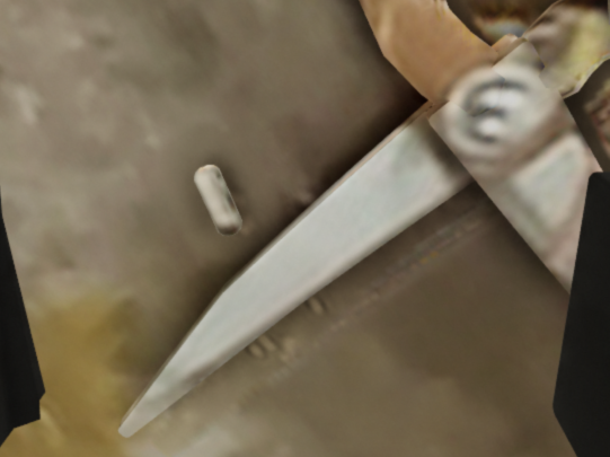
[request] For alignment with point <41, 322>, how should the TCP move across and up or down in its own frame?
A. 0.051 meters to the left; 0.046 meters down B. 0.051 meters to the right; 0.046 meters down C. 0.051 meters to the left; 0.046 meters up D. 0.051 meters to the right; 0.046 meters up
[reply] A. 0.051 meters to the left; 0.046 meters down
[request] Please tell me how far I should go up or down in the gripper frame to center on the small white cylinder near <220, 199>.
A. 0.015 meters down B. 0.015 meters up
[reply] A. 0.015 meters down
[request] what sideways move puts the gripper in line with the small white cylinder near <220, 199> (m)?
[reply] 0.012 meters to the left
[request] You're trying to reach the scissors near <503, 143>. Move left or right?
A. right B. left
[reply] A. right
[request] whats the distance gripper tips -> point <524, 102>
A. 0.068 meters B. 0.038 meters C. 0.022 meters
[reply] A. 0.068 meters
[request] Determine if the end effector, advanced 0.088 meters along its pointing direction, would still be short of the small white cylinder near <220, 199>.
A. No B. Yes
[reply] A. No
